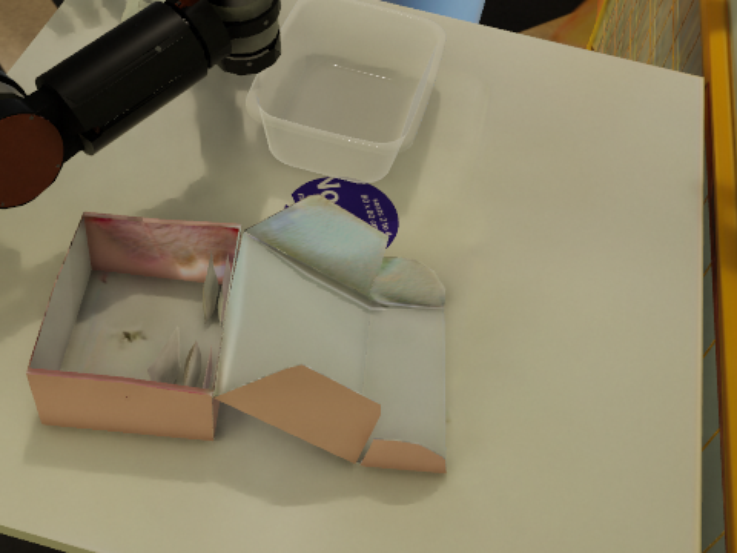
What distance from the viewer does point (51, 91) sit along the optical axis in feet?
2.466

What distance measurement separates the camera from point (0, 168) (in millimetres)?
744

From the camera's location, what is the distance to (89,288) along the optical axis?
0.879m

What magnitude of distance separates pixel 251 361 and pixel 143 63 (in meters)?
0.261

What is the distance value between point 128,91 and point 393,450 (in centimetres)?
36.6

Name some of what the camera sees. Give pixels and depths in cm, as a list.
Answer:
- clear plastic container (363, 89): 110.8 cm
- white tea bag (168, 361): 79.1 cm

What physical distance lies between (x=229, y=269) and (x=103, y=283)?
12.7 centimetres

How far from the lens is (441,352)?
0.880 meters

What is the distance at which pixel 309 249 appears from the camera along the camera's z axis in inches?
34.01

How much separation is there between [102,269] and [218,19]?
26.5 cm

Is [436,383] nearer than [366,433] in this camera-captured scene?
No

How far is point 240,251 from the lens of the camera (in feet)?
2.729

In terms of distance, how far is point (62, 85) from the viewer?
29.35 inches

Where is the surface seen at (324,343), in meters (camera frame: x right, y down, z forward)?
(-0.039, 0.060, 0.842)

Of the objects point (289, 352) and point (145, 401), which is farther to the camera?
point (289, 352)

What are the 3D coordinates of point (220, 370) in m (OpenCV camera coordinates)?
(-0.120, 0.076, 0.755)

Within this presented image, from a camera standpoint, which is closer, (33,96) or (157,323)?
(33,96)

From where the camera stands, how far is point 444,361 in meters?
0.874
